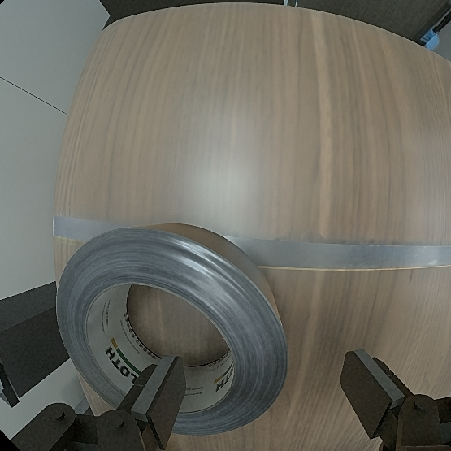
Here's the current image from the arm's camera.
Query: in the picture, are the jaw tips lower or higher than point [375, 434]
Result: The jaw tips are higher in the picture.
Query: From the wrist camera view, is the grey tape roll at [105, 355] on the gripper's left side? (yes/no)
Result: yes
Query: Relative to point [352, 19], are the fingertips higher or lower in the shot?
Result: In the shot, the fingertips appear lower than point [352, 19].
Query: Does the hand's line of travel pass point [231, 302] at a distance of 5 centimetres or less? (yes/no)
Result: yes
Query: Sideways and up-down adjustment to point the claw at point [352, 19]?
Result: About 9.3 centimetres right and 25.6 centimetres up.
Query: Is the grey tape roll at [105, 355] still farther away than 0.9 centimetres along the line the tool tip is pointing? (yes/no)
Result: yes
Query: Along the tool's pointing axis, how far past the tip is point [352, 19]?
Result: Roughly 6.1 centimetres.
